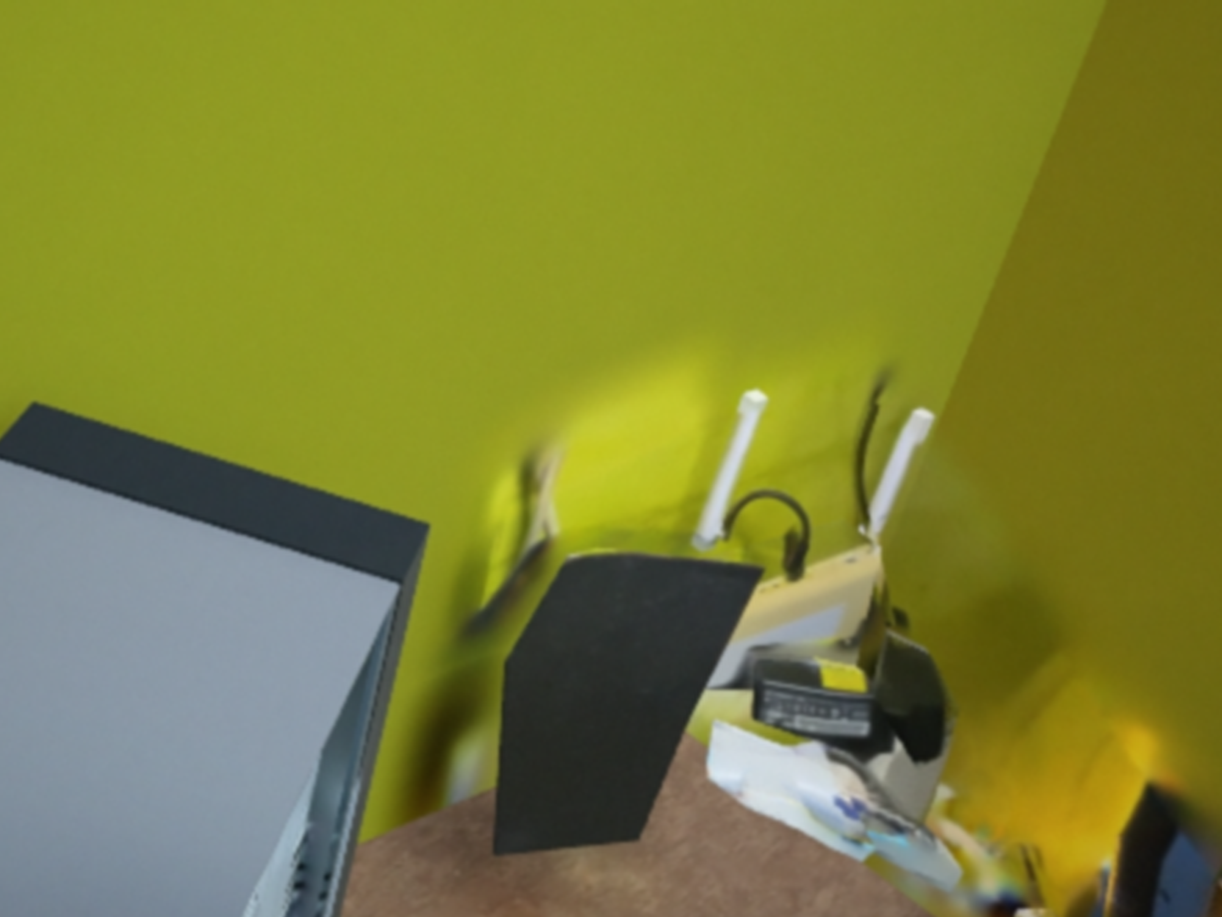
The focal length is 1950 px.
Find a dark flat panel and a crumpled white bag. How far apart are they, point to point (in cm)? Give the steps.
Dark flat panel: at (588, 724), depth: about 117.1 cm
Crumpled white bag: at (813, 807), depth: about 118.7 cm
Difference in the image plane: about 14.7 cm
Depth difference = 118.7 - 117.1 = 1.6 cm
Total distance = sqrt(difference in the image plane^2 + depth difference^2) = sqrt(14.7^2 + 1.6^2) = 14.8 cm
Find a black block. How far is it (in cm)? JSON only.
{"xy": [852, 710], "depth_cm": 127.2}
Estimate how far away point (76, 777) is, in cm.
63.8
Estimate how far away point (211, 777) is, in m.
0.650
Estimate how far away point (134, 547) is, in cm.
74.2
